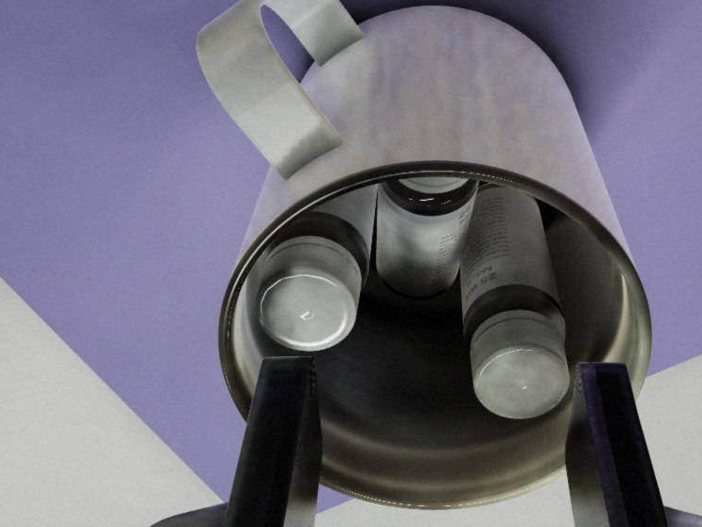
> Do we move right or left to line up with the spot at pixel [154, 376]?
left
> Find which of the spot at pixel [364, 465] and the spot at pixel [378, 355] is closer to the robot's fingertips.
spot at pixel [364, 465]
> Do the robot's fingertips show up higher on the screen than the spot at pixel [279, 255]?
no
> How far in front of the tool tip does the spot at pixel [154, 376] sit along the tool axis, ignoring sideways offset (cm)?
12.2
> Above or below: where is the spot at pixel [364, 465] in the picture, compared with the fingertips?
below
